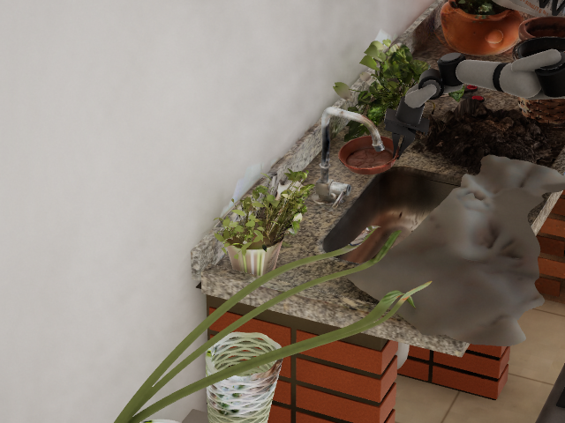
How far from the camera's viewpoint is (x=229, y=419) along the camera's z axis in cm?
301.3

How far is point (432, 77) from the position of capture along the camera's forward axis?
10.925 feet

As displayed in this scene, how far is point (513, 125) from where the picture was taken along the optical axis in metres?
3.637

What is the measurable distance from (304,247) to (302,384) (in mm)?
296

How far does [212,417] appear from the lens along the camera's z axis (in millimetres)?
3049

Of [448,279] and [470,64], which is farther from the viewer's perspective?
[470,64]

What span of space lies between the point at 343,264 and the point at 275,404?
0.358 m

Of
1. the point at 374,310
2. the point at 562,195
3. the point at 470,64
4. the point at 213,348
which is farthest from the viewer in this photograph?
the point at 562,195

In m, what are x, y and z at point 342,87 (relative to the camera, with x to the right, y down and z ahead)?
(0.144, -0.295, 3.554)

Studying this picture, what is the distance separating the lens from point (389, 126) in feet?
11.108

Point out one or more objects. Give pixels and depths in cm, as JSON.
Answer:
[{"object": "chrome tap", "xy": [322, 184], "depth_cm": 337.4}, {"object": "green strap-leaved plant", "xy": [300, 346], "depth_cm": 262.8}, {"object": "potted plant", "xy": [243, 237], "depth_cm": 312.2}, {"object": "green uprooted plant", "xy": [401, 63], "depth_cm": 362.8}]

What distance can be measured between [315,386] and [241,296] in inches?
22.77

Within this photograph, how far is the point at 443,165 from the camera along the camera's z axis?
3.545m

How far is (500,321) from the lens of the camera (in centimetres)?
292.9

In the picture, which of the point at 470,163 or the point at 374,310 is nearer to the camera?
the point at 374,310

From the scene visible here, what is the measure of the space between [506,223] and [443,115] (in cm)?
65.3

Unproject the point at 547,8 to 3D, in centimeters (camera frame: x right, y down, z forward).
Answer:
(69.8, -53.5, 393.4)

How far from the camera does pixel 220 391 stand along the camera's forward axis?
9.767 feet
